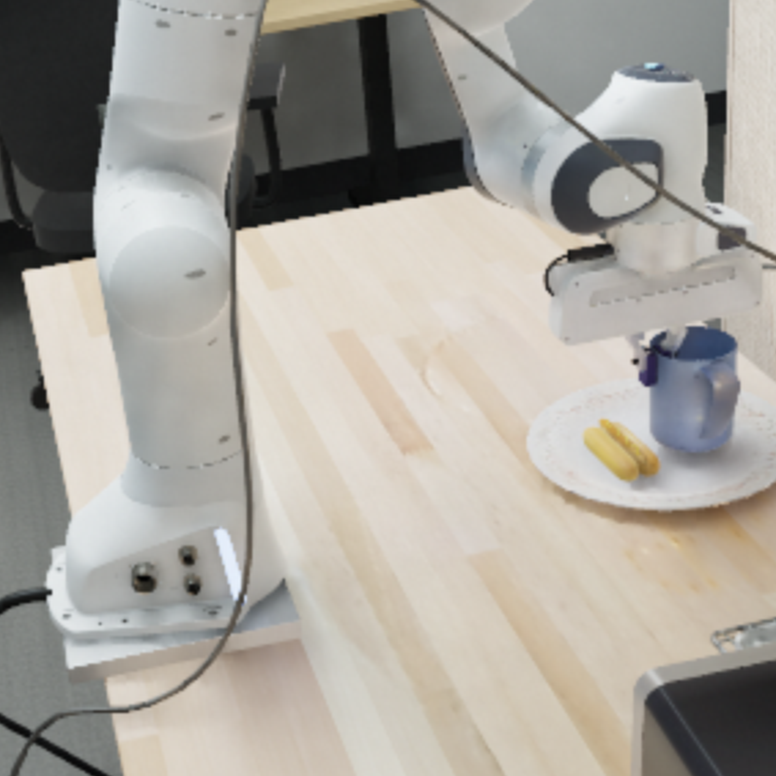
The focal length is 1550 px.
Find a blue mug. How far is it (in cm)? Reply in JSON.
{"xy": [689, 385], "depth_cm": 147.9}
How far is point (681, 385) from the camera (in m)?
1.48
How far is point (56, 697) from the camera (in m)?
2.61
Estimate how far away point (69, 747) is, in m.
2.49
